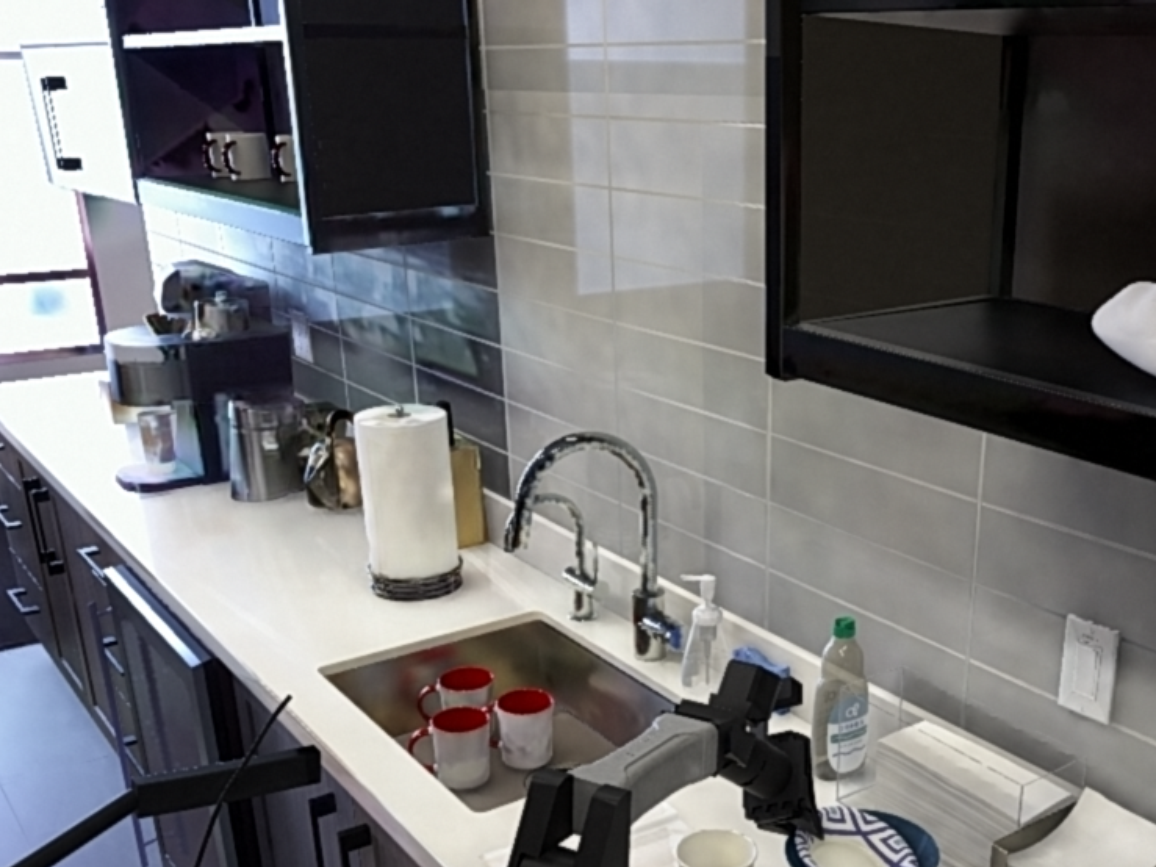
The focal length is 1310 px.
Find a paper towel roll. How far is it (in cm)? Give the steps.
Pixel: (391, 445)
Opposite edges: (362, 506), (453, 498)
Span in the image = sqrt((453 - 362)**2 + (506 - 498)**2) = 91 px
Physical span ~ 15.7 cm
Depth = focal length * physical span / span in the image = 1310 * 15.7 / 91 = 226.0 cm
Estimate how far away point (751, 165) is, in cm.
176.8
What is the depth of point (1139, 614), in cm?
142.6
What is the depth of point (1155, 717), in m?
1.441
